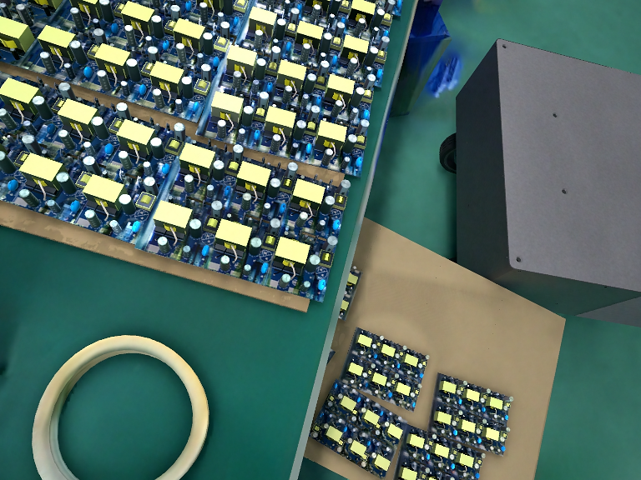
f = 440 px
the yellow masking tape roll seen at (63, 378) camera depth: 25.5 cm.
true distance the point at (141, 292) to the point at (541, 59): 103.1 cm.
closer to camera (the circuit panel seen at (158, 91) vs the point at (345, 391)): The circuit panel seen at (158, 91).
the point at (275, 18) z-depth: 38.0 cm.
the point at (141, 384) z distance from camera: 27.4 cm.
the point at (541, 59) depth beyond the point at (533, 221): 17.1 cm.
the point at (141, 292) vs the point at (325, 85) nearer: The point at (141, 292).
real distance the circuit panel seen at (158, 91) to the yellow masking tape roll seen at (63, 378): 20.9 cm.
